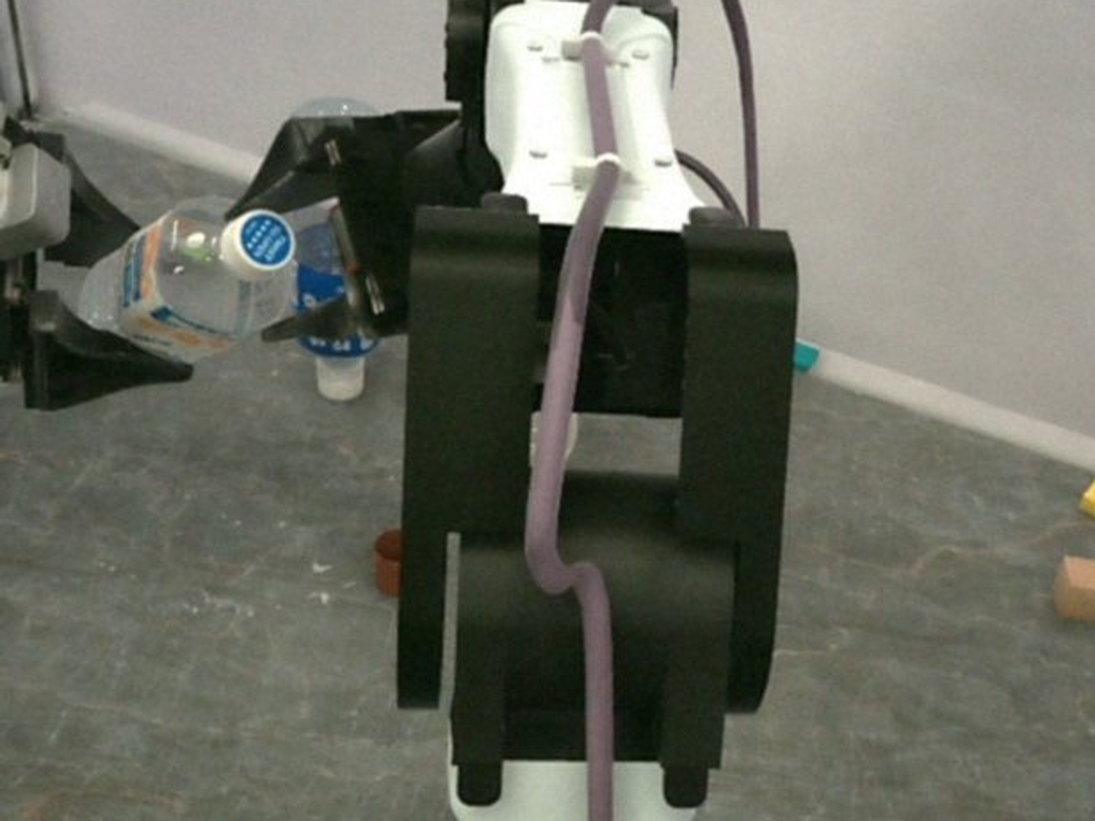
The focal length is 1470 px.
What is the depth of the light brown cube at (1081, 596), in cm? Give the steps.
Real size: about 3.8 cm
Opposite edges: (1079, 619), (1087, 559)
Apparent size = sqrt((1087 - 1079)^2 + (619 - 559)^2) = 61 px
Distance from the camera = focal length * real size / apparent size = 1470 * 3.8 / 61 = 91.6 cm
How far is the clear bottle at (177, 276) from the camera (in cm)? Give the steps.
Real size: about 7.4 cm
Opposite edges: (144, 227), (227, 348)
Apparent size = sqrt((227 - 144)^2 + (348 - 227)^2) = 147 px
Distance from the camera = focal length * real size / apparent size = 1470 * 7.4 / 147 = 74.0 cm
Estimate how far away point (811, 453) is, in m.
1.028
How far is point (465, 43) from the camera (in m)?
0.531
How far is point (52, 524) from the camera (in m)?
0.884
